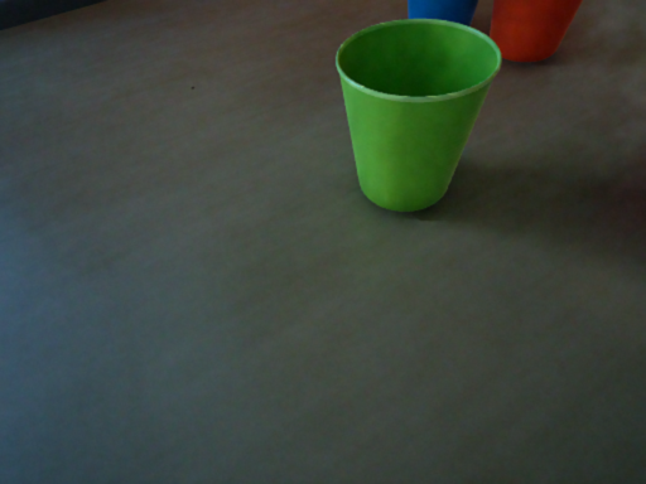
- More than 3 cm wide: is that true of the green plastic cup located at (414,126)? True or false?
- True.
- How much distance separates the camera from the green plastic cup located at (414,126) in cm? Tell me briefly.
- 17.5 cm.
